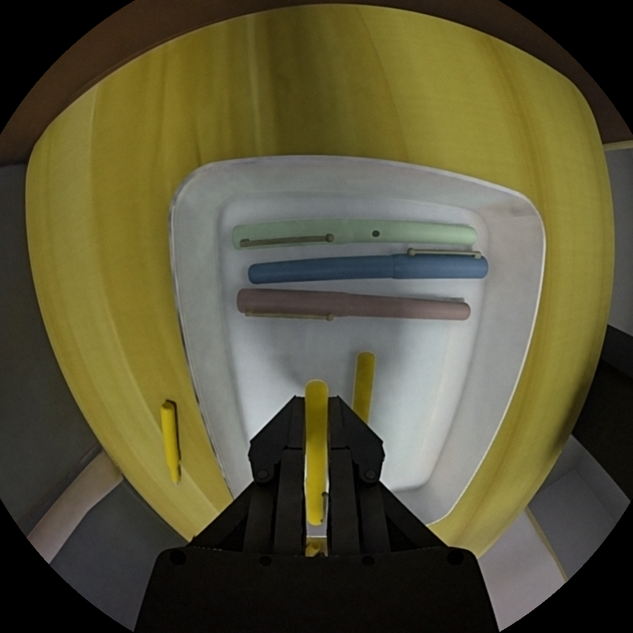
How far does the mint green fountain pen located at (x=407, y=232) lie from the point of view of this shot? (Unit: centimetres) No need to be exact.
It's about 12 cm away.
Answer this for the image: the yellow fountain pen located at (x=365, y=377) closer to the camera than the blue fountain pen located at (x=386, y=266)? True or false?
false
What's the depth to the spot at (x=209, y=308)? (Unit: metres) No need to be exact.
Roughly 0.13 m.
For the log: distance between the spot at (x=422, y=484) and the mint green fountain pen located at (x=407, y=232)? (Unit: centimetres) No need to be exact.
I get 24 cm.
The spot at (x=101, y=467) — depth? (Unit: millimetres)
The spot at (x=101, y=467) sits about 189 mm away.
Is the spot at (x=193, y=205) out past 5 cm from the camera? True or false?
true
